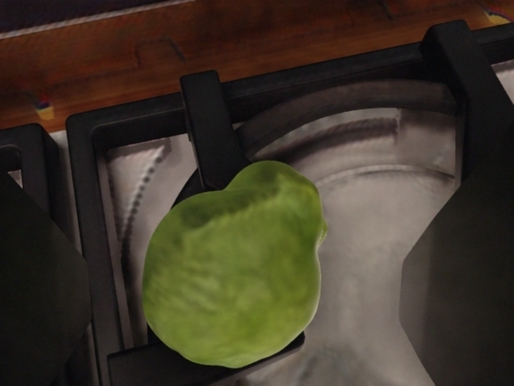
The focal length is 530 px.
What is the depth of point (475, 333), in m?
0.065
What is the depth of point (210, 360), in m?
0.085
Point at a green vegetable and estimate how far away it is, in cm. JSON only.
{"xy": [214, 293], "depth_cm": 7.6}
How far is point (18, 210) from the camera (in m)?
0.068
